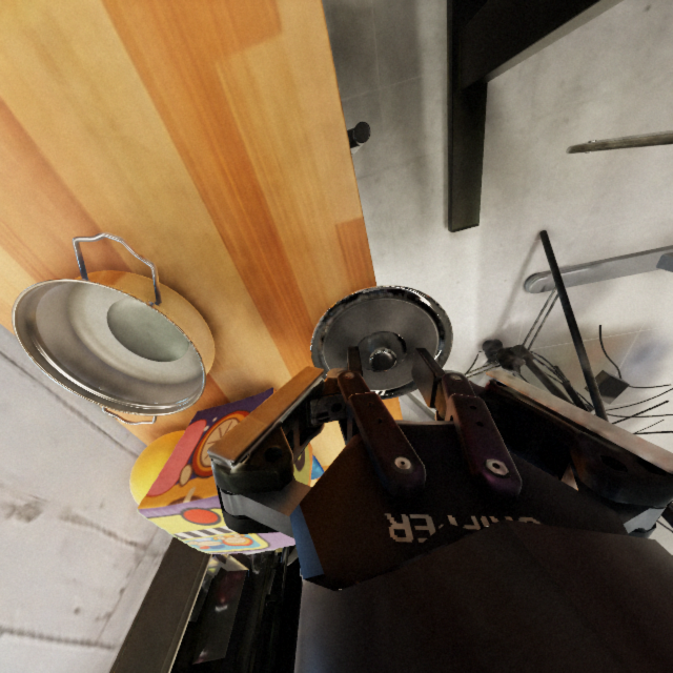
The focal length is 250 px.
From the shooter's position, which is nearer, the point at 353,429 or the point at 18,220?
the point at 353,429

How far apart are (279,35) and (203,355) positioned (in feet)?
0.495

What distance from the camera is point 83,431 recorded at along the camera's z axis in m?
0.197

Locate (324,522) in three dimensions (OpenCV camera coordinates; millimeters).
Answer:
(-3, 45, 60)

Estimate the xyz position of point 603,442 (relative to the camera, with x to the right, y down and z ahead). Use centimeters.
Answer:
(8.6, 3.4, 8.0)

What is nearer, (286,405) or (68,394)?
(286,405)

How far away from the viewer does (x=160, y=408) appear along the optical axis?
6.80 inches

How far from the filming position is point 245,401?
191mm

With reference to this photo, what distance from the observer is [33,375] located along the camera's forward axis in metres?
0.175

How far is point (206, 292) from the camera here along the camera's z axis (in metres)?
0.152

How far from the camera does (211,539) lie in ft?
0.525

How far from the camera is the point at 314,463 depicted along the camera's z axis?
247 mm

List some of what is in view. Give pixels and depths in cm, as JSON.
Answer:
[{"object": "small silver pan", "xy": [103, 357], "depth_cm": 17.5}, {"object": "light stand", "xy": [514, 361], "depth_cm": 72.1}]

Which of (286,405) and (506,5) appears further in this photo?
(506,5)

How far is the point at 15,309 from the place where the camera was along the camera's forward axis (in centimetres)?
12.4

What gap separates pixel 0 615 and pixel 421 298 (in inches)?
12.18

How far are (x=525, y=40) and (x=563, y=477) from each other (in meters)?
0.516
